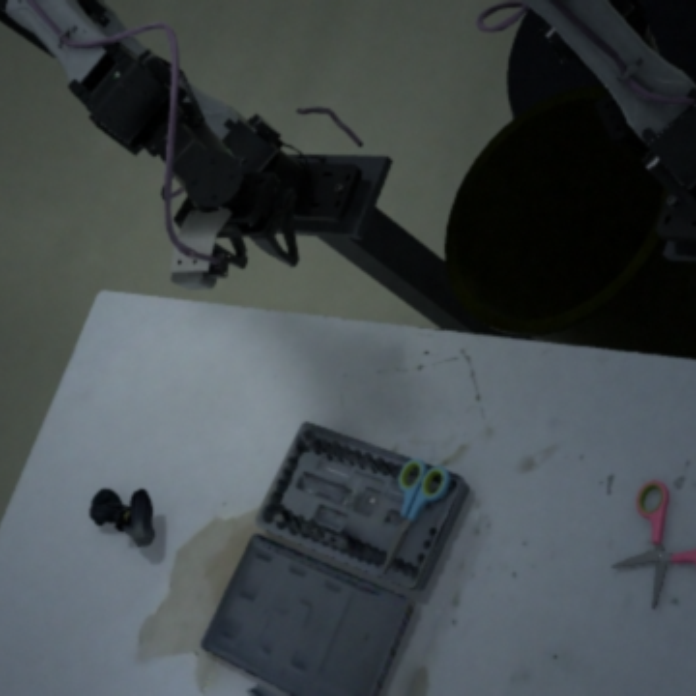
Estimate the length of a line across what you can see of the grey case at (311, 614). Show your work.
True size: about 13.9 cm
Opposite edges: (280, 689), (333, 564)
Apparent size = sqrt((333 - 280)^2 + (689 - 564)^2) = 136 px
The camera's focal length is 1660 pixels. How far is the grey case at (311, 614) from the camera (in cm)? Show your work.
Distance = focal length * true size / apparent size = 1660 * 13.9 / 136 = 169.7 cm
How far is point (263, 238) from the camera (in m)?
1.653
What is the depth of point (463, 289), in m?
1.884
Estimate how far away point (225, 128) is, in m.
1.857
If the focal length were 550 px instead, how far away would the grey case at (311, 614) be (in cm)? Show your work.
Distance = focal length * true size / apparent size = 550 * 13.9 / 136 = 56.2 cm
